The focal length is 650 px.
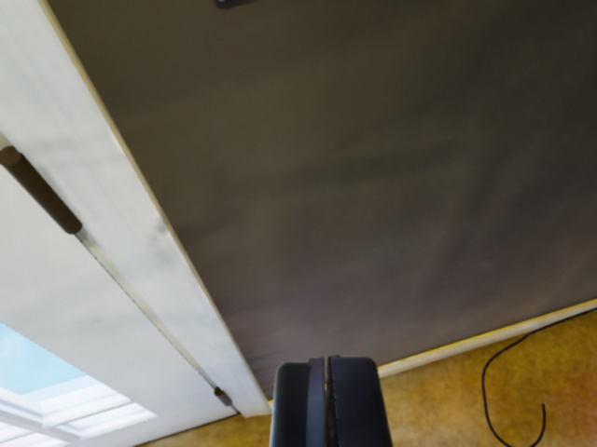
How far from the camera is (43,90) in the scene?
1.120 feet

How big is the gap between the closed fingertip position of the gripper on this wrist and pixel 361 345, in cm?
102.3

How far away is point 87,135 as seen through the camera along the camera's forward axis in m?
0.38

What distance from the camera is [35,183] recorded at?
40.9cm

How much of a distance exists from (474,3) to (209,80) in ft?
0.55

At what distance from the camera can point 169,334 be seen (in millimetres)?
779

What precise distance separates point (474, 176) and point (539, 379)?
0.86m

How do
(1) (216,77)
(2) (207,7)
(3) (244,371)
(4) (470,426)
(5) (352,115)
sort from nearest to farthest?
(2) (207,7), (1) (216,77), (5) (352,115), (3) (244,371), (4) (470,426)

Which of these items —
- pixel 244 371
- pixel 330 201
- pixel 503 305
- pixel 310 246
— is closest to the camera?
pixel 330 201

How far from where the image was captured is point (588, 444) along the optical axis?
1.27 meters

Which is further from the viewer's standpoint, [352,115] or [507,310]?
[507,310]

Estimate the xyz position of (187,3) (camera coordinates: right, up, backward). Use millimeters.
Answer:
(-57, 113, -332)

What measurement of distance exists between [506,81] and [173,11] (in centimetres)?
26.9

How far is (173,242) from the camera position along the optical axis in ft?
1.75

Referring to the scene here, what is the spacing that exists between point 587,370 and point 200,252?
1.04 m

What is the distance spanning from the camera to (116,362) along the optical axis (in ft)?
2.64

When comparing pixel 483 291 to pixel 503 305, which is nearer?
pixel 483 291

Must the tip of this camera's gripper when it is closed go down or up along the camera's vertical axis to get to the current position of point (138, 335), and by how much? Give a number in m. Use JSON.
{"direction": "down", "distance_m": 0.101}

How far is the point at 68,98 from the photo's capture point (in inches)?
13.70

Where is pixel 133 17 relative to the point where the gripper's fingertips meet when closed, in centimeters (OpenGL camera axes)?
(-8.8, 13.3, -23.3)

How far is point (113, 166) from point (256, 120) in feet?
0.32

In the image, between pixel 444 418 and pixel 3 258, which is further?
pixel 444 418

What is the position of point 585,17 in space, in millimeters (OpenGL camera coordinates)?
(197, 142, -443)

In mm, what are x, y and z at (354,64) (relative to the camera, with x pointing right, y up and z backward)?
(36, 102, -416)

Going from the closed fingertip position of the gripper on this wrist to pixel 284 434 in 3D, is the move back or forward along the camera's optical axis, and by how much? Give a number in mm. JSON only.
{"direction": "back", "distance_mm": 20}

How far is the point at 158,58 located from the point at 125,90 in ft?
0.10

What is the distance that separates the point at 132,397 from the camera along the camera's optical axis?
96.9 cm
